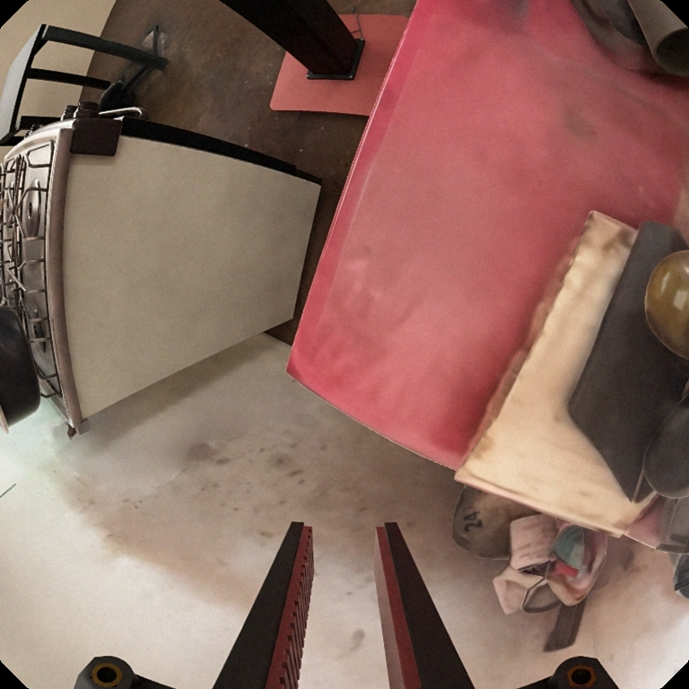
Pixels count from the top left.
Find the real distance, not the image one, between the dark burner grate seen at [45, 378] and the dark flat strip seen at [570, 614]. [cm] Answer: That's roughly 122.1 centimeters.
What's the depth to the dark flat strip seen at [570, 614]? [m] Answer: The camera is 0.441 meters from the dark flat strip seen at [570, 614].
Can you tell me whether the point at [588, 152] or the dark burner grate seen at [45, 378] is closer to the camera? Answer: The point at [588, 152], I think.
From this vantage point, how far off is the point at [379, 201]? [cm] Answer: I'd say 23.4 centimeters.
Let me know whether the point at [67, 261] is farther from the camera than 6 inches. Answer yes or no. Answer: yes
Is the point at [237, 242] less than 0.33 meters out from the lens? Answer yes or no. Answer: no
